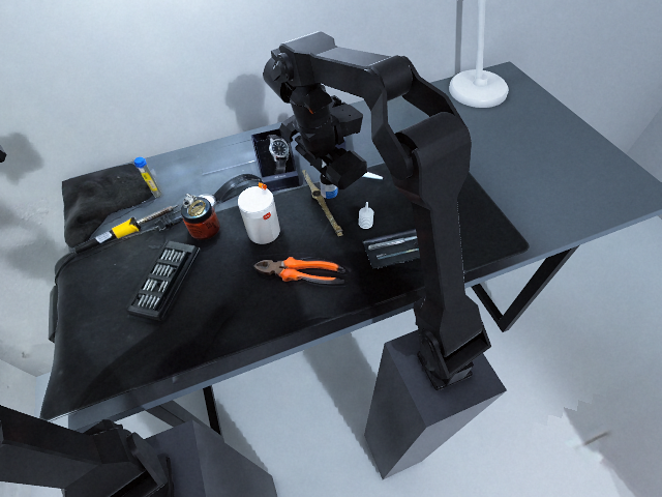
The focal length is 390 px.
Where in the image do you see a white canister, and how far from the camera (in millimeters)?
(263, 224), 721 millimeters

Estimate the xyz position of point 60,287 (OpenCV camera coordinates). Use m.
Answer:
(-0.511, 0.073, 0.740)

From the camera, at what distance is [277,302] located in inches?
27.37

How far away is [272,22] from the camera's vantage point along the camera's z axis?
31.85 inches

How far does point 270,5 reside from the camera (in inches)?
30.85

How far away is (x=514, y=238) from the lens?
0.762 meters

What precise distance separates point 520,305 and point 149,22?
131.3 centimetres

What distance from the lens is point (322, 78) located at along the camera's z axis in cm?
49.3

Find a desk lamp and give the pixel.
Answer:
[464, 89]

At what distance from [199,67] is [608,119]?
5.202 feet

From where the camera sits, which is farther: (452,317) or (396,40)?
(396,40)

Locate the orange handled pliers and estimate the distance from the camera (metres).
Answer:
(282,271), 0.715 metres

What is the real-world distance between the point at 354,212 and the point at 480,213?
0.257m

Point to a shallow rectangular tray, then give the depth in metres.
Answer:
(402, 247), 0.754 metres

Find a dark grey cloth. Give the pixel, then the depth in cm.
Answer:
(106, 188), 82.3 cm

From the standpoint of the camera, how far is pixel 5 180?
85.3cm

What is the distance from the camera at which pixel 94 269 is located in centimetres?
74.6

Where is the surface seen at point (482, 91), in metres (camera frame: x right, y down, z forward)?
(0.390, -0.404, 1.010)

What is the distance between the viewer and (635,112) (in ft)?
5.273

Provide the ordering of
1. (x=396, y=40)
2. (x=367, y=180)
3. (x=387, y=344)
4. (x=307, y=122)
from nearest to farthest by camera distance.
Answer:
(x=307, y=122), (x=387, y=344), (x=367, y=180), (x=396, y=40)

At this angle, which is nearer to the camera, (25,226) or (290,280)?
(290,280)

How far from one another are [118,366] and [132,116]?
0.529 metres

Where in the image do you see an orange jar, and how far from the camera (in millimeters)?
(202, 230), 752 millimeters
